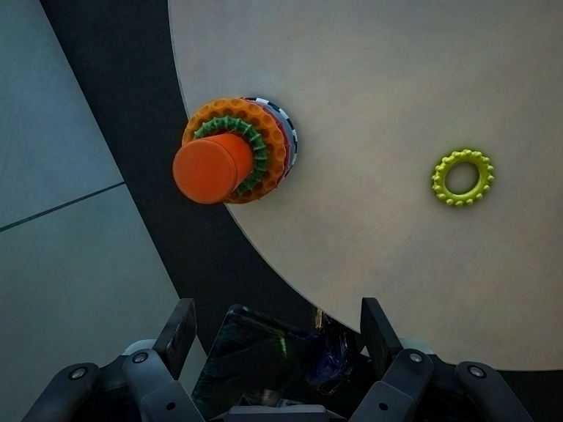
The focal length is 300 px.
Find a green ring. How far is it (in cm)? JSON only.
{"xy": [247, 185], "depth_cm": 24.0}
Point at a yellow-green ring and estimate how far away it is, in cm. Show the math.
Position in the image: (484, 177)
Edges: (462, 150), (462, 204)
Size in the image = 204 - 150 = 54 px
True size: about 6.4 cm
Depth = focal length * true size / size in the image = 300 * 6.4 / 54 = 35.6 cm
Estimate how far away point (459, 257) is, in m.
0.390
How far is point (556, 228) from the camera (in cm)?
37.0
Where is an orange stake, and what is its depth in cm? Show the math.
Position in the image: (206, 163)
Edges: (208, 137), (221, 200)
Size in the image = sqrt((221 - 208)^2 + (200 - 137)^2) = 64 px
True size: about 3.9 cm
Depth = focal length * true size / size in the image = 300 * 3.9 / 64 = 18.3 cm
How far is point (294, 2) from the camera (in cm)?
31.4
